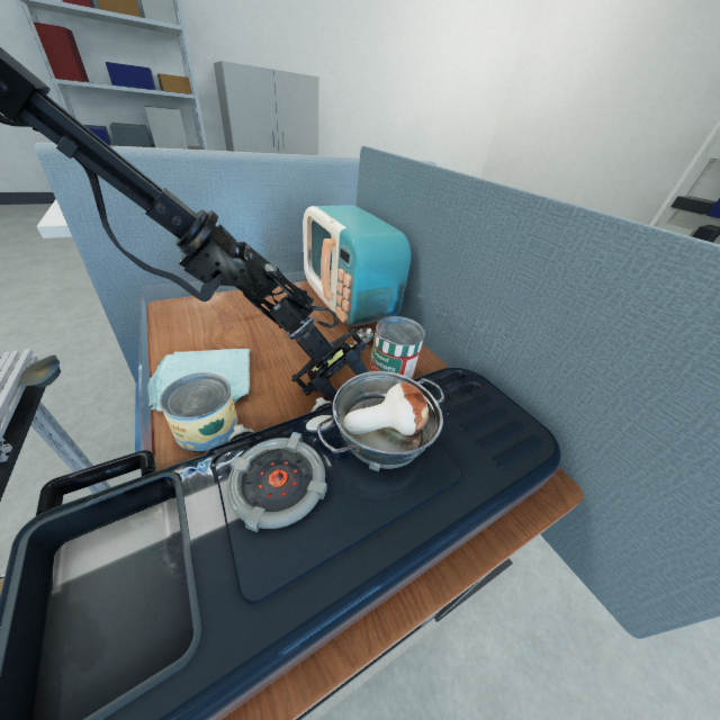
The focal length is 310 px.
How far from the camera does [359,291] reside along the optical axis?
1.561ft

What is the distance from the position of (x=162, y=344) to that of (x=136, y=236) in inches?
9.77

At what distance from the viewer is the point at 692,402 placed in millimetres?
247

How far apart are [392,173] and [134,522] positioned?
56.3 centimetres

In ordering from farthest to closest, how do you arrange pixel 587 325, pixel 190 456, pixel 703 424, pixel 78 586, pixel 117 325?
pixel 117 325 > pixel 190 456 > pixel 587 325 > pixel 703 424 > pixel 78 586

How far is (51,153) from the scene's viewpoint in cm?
46.5

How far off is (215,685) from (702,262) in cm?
42.1

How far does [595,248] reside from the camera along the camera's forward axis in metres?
0.28

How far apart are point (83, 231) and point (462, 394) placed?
0.67 meters

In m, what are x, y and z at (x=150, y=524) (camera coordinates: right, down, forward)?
(-0.176, 0.138, 0.257)

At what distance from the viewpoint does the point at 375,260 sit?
0.46 m

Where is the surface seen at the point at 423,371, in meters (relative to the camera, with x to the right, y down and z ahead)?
(0.097, 0.018, 0.469)

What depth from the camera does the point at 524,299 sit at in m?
0.35

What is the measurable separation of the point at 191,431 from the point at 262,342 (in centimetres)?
20.7

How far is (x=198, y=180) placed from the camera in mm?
564

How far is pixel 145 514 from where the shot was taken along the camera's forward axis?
0.26m

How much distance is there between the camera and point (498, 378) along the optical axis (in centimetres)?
41.2

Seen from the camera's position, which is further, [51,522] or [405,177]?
[405,177]

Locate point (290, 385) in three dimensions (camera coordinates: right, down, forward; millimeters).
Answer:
(-95, 35, 419)

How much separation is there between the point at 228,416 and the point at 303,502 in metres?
0.14

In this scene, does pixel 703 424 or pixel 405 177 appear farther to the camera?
pixel 405 177

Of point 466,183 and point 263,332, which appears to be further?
point 263,332

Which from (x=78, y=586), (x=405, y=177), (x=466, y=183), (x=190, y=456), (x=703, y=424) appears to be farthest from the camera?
(x=405, y=177)
